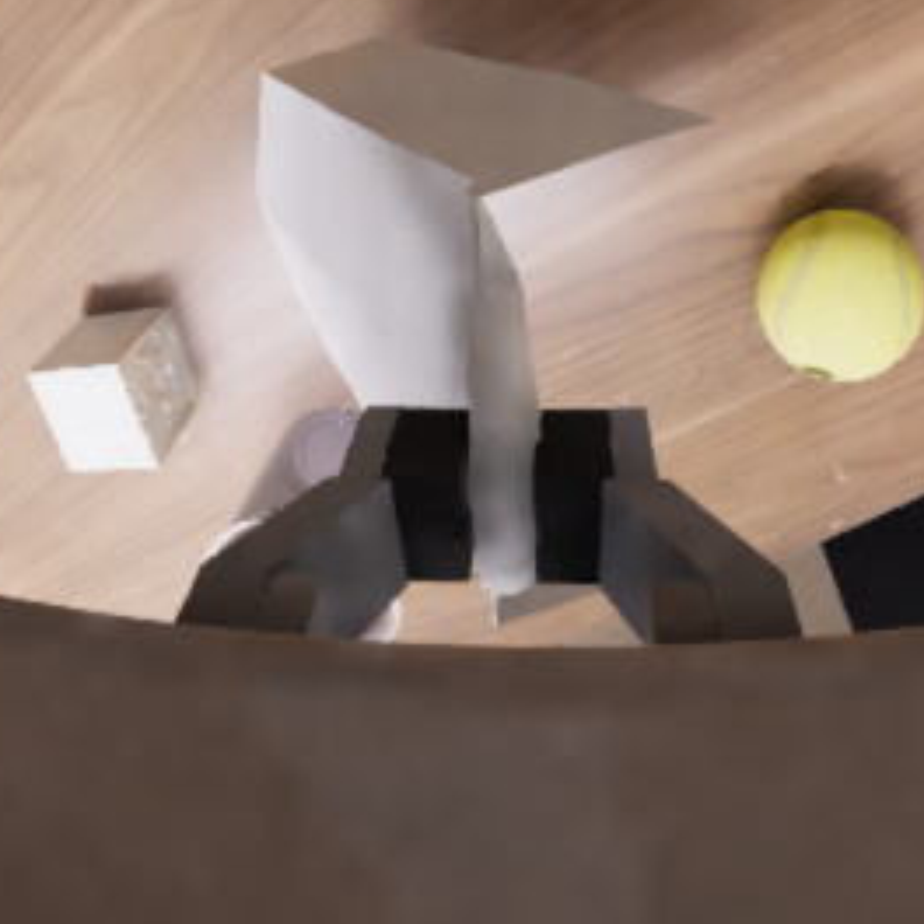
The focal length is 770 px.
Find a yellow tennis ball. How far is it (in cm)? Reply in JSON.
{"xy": [834, 278], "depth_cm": 25.3}
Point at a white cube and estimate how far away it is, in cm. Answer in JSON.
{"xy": [103, 379], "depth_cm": 27.7}
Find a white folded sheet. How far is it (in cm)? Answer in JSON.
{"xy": [379, 176], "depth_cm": 11.6}
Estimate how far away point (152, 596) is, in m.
0.420
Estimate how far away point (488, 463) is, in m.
0.092
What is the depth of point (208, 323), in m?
0.325
